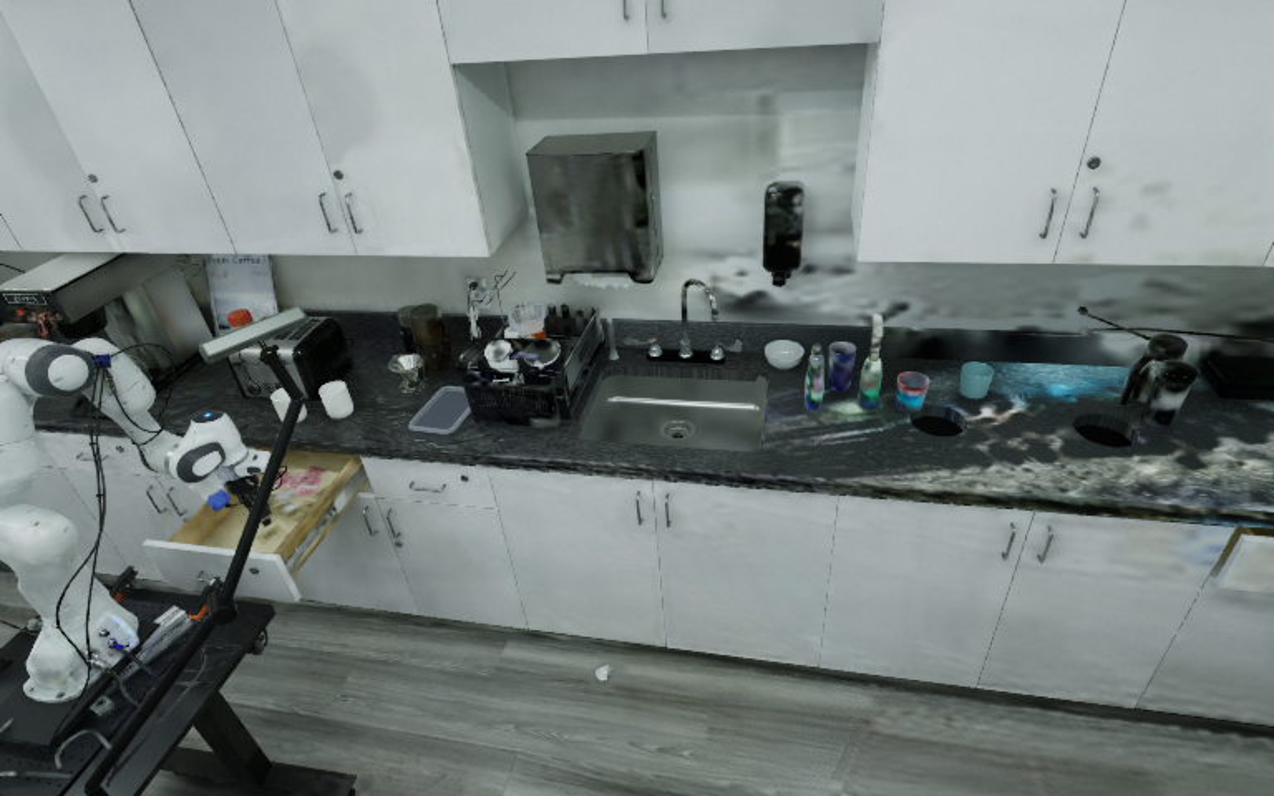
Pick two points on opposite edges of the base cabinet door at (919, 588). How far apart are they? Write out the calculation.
True span: about 44.6 cm
Edge pixels: (829, 578), (1004, 598)
Span in the image = sqrt((1004 - 829)^2 + (598 - 578)^2) = 176 px
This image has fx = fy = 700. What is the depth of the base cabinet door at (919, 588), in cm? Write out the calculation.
Depth = focal length * true span / span in the image = 700 * 44.6 / 176 = 177.4 cm
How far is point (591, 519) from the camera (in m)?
1.996
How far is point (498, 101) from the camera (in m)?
1.902
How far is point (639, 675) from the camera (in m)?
2.312
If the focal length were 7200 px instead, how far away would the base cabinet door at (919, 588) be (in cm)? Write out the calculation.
Depth = focal length * true span / span in the image = 7200 * 44.6 / 176 = 1824.5 cm
